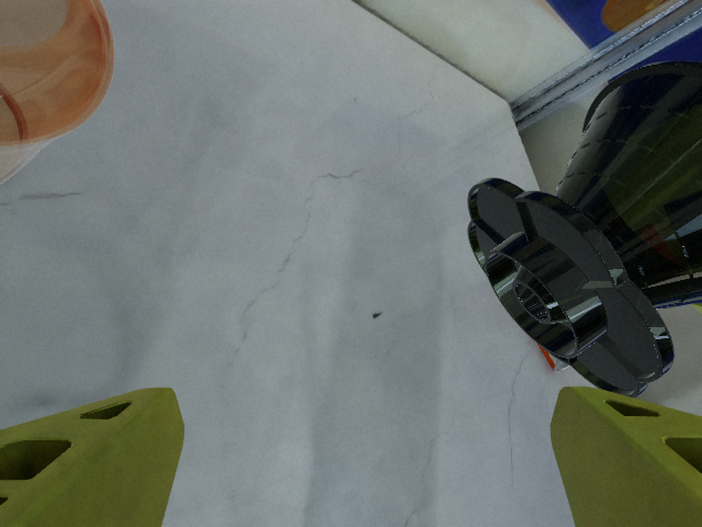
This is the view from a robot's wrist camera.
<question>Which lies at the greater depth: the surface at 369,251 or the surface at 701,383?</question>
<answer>I'd go with the surface at 701,383.</answer>
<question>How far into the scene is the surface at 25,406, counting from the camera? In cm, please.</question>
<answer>About 18.9 centimetres from the camera.</answer>
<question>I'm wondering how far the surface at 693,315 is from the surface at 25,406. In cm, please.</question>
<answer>My estimate is 72.5 centimetres.</answer>
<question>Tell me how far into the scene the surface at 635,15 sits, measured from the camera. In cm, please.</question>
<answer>The surface at 635,15 sits about 66.3 centimetres away.</answer>
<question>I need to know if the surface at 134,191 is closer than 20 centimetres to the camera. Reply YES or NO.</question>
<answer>NO</answer>
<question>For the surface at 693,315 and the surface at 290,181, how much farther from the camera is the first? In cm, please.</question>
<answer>That's about 28.7 centimetres.</answer>
